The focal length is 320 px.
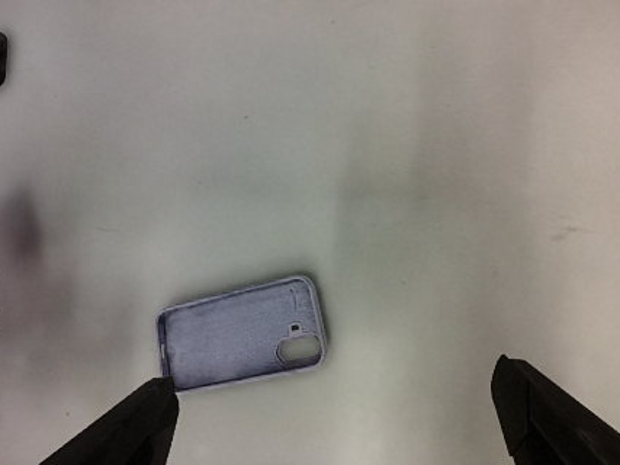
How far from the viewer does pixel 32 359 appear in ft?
1.134

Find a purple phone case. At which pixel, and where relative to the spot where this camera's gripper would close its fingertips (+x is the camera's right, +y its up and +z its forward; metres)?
[225, 345], offset (-0.082, -0.050, 0.189)

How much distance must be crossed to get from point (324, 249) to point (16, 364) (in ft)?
1.139

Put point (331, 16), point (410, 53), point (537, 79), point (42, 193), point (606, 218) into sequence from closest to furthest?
point (606, 218) < point (537, 79) < point (410, 53) < point (331, 16) < point (42, 193)

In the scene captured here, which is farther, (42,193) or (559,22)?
(42,193)

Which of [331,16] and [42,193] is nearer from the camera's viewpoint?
[331,16]

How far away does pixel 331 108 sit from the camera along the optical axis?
0.970 feet

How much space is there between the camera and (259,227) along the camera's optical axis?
29.8 centimetres

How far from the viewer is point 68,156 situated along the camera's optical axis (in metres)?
0.373

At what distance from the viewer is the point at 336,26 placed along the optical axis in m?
0.306

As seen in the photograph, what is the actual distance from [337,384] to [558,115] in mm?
277

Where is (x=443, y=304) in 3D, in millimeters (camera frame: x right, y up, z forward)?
(106, -56, 246)

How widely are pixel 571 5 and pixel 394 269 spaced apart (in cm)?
26.1

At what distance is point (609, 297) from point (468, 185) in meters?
0.125

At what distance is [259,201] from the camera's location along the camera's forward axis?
0.991ft

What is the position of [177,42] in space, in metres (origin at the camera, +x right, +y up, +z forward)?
(-0.142, 0.205, 0.355)

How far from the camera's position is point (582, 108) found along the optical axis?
0.782ft

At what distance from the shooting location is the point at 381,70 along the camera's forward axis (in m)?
0.288
